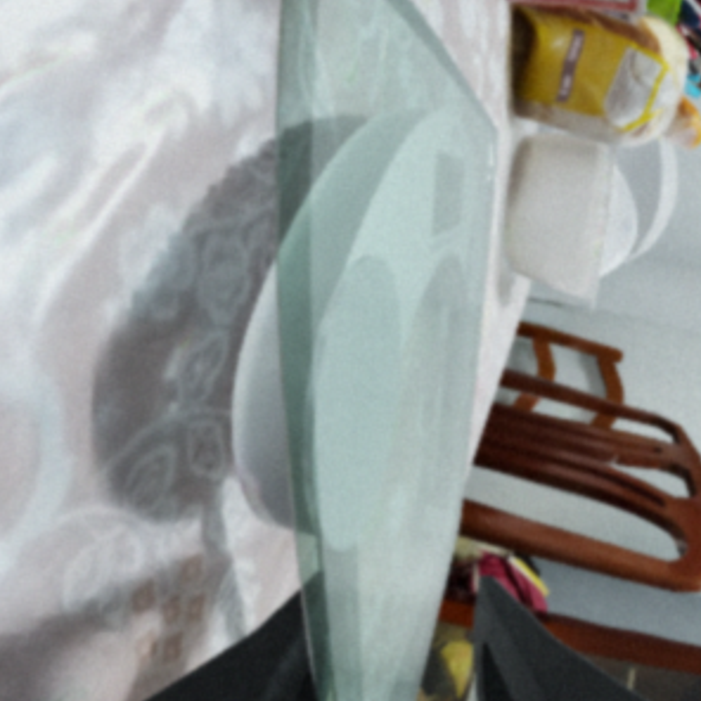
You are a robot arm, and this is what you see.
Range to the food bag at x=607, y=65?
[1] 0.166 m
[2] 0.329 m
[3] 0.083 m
2
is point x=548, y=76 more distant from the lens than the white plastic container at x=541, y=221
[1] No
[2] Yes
1
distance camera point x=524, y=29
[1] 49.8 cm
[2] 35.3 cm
2
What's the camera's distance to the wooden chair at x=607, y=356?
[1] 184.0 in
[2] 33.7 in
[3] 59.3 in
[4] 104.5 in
3
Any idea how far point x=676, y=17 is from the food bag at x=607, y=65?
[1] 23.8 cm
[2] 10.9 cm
2
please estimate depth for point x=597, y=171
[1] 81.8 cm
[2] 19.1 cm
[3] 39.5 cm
3
